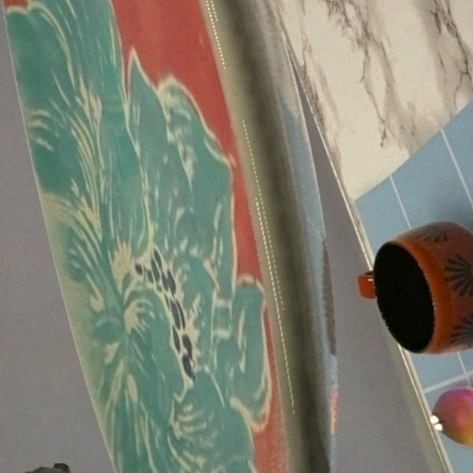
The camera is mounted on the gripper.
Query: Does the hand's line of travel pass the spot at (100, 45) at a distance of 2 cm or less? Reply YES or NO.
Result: NO.
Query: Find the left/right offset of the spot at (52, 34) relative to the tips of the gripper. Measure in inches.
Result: Around 2.1 in to the left.
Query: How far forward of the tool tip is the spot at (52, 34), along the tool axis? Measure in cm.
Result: About 17.2 cm, forward only.
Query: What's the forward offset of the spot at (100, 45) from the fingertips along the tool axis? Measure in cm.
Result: The spot at (100, 45): 14.5 cm.
